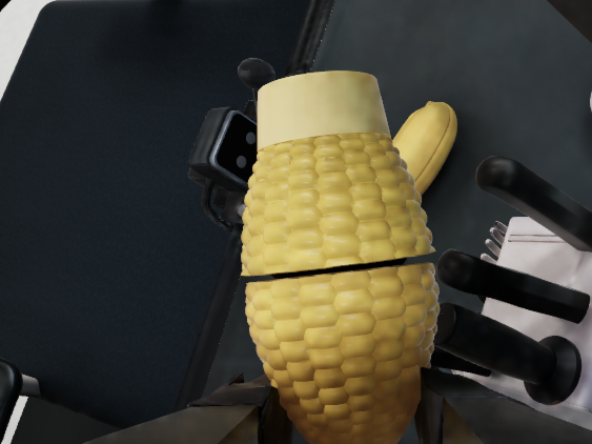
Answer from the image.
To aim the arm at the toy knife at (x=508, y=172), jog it 4.8 cm to the right and 2.5 cm up.
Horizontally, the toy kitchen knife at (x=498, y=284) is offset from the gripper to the right.
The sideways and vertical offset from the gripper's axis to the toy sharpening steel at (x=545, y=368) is 6.1 cm to the right and 3.8 cm down.
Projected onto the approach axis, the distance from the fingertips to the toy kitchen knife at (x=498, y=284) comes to 6.8 cm.
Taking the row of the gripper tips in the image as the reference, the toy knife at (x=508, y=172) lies above it.
